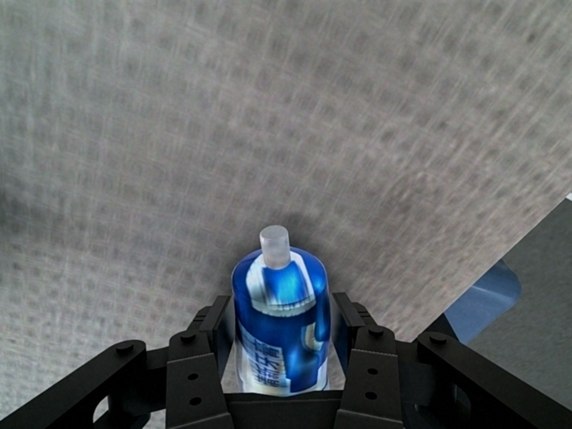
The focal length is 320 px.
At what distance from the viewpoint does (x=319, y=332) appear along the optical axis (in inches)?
5.04

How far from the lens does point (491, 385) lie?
0.079 meters

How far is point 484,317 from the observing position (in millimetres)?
706

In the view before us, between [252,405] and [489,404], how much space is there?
0.187 feet

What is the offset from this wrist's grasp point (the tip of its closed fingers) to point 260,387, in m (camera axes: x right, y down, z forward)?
(-0.010, 0.034, 0.003)

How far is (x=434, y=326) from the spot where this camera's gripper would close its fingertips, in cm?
34.9

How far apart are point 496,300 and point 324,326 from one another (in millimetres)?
697

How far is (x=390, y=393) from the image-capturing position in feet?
0.228

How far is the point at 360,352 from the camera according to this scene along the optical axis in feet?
0.283

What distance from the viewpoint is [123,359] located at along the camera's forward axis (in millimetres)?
93

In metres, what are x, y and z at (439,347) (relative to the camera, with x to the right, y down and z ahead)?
(0.047, 0.041, 0.097)

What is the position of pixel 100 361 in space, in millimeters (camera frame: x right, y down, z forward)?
(-54, 43, 93)

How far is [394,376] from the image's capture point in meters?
0.075

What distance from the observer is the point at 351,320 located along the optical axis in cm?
11.8

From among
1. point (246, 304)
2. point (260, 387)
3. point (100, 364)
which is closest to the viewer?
point (100, 364)

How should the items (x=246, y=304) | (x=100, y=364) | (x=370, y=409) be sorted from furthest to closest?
(x=246, y=304)
(x=100, y=364)
(x=370, y=409)

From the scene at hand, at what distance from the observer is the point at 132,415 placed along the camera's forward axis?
9.6 centimetres

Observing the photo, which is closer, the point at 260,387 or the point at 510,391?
the point at 510,391

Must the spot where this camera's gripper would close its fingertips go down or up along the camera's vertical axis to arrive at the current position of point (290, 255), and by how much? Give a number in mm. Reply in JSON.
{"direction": "up", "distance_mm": 31}

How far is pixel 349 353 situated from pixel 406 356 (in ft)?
0.070

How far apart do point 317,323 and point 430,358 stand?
0.139ft

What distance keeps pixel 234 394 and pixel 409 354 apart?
57 mm

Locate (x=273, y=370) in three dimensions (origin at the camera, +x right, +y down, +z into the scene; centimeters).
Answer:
(-0.5, 6.6, 13.5)

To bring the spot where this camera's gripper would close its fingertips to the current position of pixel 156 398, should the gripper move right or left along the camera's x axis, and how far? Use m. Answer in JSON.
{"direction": "left", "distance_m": 0.038}

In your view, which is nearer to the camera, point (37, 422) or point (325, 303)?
point (37, 422)

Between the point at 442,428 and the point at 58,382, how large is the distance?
0.107m
